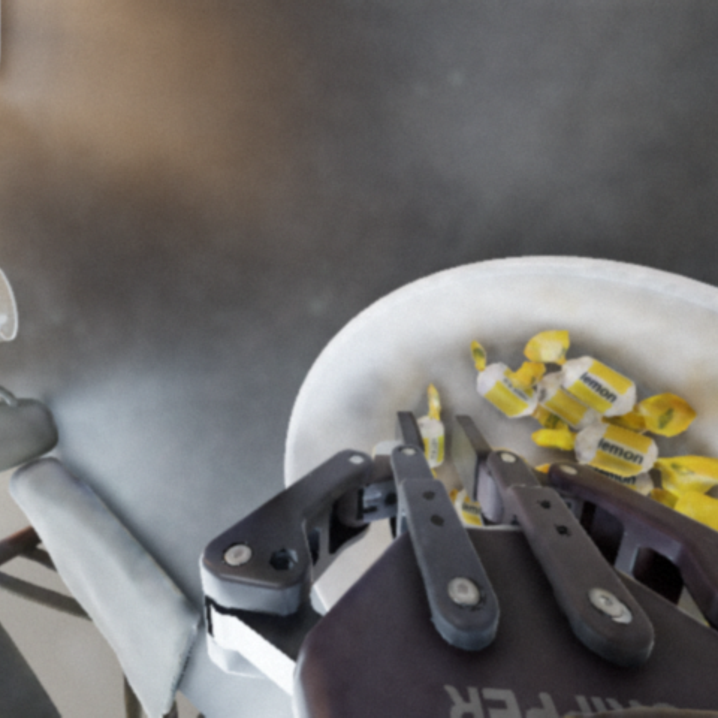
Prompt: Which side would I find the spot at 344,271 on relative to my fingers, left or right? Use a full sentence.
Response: Compared with the jaws, the spot at 344,271 is off to the left.

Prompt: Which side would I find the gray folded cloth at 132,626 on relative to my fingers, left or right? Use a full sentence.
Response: Compared with the jaws, the gray folded cloth at 132,626 is off to the left.

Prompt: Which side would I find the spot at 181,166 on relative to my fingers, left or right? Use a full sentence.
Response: Compared with the jaws, the spot at 181,166 is off to the left.

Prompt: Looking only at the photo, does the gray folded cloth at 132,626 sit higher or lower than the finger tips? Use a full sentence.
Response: The gray folded cloth at 132,626 is lower in the photo.

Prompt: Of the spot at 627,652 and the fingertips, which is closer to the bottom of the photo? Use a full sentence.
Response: The spot at 627,652 is closer to the bottom edge than the fingertips.

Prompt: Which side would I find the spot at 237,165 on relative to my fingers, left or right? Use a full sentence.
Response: Compared with the jaws, the spot at 237,165 is off to the left.

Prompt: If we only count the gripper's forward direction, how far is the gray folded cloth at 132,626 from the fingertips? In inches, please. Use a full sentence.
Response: The remaining forward travel before the fingers are even with the gray folded cloth at 132,626 is 4.9 inches.

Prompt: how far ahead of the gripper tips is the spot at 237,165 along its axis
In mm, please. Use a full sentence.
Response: Looking down the gripper's axis, the fingertips are behind the spot at 237,165 by 86 millimeters.

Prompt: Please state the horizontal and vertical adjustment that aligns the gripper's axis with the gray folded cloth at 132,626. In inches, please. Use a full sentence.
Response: To center the gray folded cloth at 132,626 on the tool axis, the gripper moves 11.1 inches to the left and 11.5 inches down.

